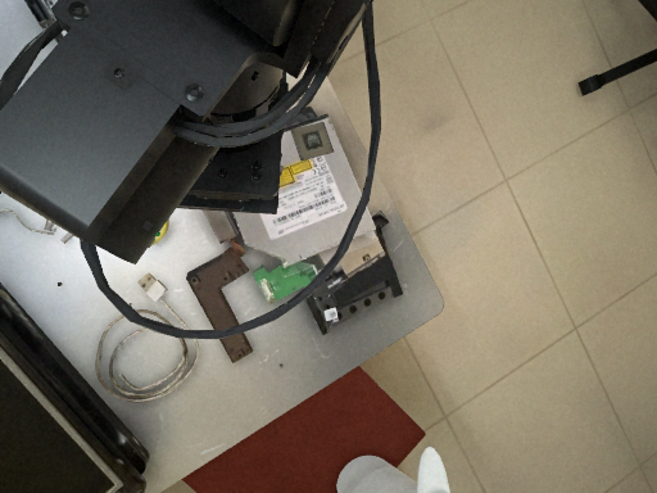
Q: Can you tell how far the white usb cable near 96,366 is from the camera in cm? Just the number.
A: 42.4
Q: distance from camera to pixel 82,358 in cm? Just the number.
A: 43.2
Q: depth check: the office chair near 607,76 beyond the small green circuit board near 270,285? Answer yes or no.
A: Yes.
